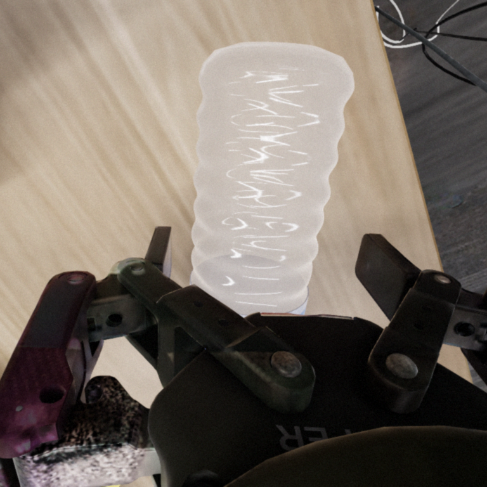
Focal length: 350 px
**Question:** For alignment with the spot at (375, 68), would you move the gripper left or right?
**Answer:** Right

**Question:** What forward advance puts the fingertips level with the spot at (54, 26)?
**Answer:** 1.3 inches

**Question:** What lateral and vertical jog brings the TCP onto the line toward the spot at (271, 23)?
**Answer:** 0.1 inches right, then 3.7 inches up

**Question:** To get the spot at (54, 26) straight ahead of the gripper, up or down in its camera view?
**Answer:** Up

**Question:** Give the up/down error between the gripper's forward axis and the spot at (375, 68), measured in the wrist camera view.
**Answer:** 2.9 inches up

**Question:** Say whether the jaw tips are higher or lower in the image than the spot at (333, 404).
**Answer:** Higher

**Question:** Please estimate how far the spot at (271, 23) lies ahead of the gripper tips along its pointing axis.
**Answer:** 1.3 inches

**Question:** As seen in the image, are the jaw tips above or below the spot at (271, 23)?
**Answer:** Below

